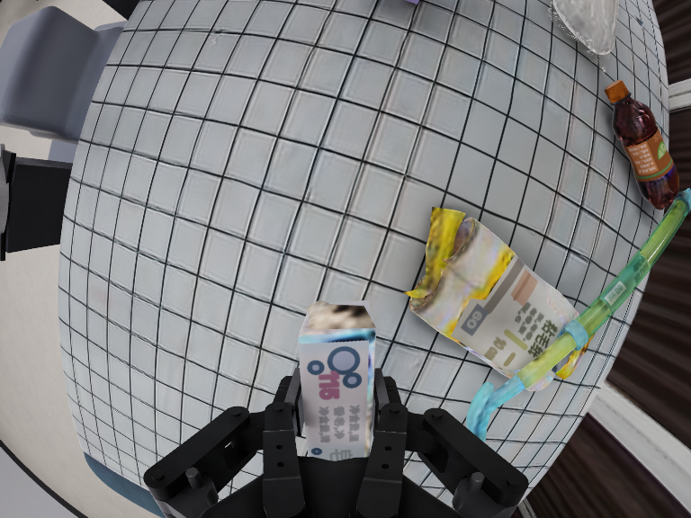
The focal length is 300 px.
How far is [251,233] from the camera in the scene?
245mm

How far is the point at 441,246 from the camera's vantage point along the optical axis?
0.227 m

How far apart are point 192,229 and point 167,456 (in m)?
0.205

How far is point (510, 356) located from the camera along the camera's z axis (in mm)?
215

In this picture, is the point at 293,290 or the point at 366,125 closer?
the point at 366,125

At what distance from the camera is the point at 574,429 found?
0.923 feet

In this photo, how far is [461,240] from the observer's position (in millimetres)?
239

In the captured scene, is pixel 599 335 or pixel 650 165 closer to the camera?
pixel 650 165

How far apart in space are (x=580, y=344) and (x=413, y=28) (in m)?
0.316

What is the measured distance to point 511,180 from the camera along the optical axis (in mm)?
236

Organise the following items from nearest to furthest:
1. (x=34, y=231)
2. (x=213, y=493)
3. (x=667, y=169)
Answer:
(x=213, y=493), (x=667, y=169), (x=34, y=231)

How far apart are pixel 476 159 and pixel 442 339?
16.4cm

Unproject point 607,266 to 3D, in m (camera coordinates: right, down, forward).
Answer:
(0.297, 0.009, 0.247)

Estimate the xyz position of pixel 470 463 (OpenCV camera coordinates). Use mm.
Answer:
(45, 73, 83)

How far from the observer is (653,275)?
27.1cm

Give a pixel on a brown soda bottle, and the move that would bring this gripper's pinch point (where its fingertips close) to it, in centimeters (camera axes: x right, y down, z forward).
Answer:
(636, 121), offset (29.9, -21.2, 1.7)

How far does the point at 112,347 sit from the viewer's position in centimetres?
26.4

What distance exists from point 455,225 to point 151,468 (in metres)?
0.240
